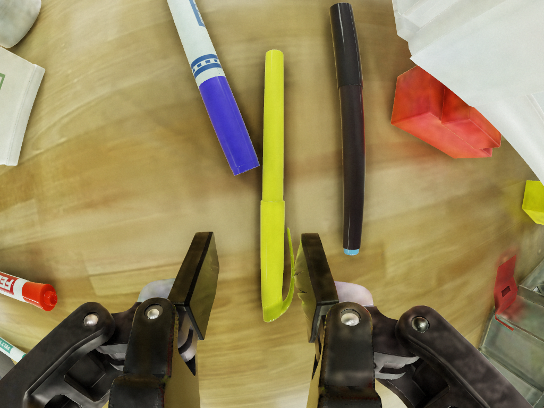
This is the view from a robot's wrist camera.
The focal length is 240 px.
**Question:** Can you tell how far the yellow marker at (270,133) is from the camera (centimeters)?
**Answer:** around 10.3 cm

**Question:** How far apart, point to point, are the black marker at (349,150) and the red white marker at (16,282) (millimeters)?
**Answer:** around 228 mm

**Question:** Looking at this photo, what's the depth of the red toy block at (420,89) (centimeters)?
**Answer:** around 9.3 cm

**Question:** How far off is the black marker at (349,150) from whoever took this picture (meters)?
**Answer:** around 0.108 m

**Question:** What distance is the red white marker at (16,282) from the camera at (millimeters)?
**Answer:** around 89 mm

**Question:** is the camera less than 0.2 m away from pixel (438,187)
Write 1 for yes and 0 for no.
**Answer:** 1

